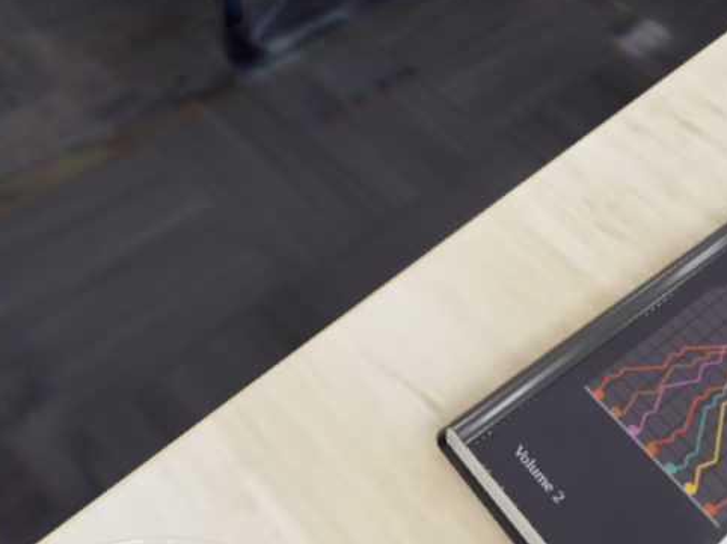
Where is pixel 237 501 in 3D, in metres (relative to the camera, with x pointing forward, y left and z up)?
(0.280, 0.054, -0.097)

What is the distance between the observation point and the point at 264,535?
0.274m

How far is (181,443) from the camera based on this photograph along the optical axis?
0.951 feet

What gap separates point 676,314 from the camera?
0.322 m

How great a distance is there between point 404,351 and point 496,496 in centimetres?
7.9

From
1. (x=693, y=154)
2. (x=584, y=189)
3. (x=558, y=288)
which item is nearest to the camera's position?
(x=558, y=288)

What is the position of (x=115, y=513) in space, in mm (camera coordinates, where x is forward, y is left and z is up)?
(272, 103, -100)

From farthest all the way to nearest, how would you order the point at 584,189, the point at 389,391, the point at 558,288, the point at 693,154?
the point at 693,154 → the point at 584,189 → the point at 558,288 → the point at 389,391

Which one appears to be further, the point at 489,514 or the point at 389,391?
the point at 389,391

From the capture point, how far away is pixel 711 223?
39.5cm

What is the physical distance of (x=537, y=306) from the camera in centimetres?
35.0

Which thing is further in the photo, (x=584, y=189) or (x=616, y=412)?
(x=584, y=189)

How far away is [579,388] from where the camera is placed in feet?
0.967

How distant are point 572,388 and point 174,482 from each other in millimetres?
178

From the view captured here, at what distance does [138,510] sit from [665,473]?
0.721 ft

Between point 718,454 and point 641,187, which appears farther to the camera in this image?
point 641,187

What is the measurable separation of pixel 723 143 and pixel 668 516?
27.2 centimetres

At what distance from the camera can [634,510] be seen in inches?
10.52

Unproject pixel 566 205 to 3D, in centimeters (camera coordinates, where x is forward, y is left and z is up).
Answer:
(39.0, -12.0, 3.9)

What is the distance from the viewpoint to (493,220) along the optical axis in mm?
378

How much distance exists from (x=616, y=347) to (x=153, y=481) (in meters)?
0.216

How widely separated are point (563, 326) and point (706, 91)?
0.238 m

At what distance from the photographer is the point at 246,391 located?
12.07 inches
